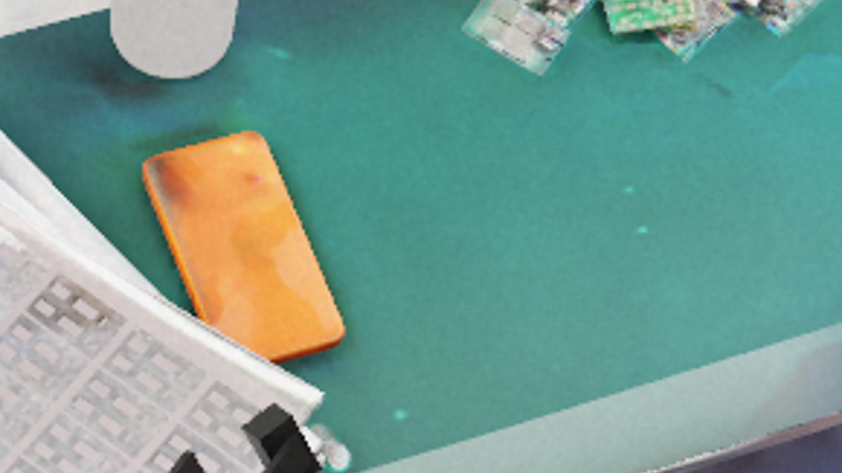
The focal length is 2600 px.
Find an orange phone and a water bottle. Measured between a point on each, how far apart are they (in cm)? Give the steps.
Orange phone: pixel (242, 227), depth ≈ 171.8 cm
Water bottle: pixel (143, 24), depth ≈ 172.7 cm
Difference in the image plane ≈ 15.1 cm
Depth difference = 172.7 - 171.8 = 0.9 cm
Total distance = √(difference in the image plane² + depth difference²) = √(15.1² + 0.9²) = 15.1 cm
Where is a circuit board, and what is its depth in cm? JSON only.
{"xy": [663, 7], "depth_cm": 180.6}
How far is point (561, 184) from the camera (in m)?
1.762
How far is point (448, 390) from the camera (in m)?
1.691
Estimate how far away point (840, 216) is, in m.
1.764
